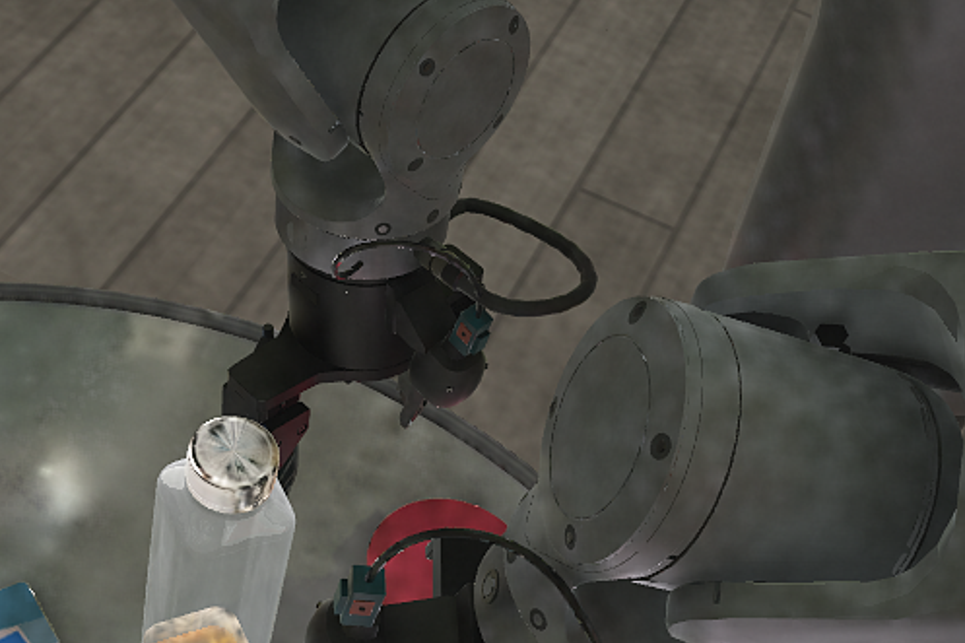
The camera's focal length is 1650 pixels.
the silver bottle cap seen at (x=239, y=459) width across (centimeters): 3.7
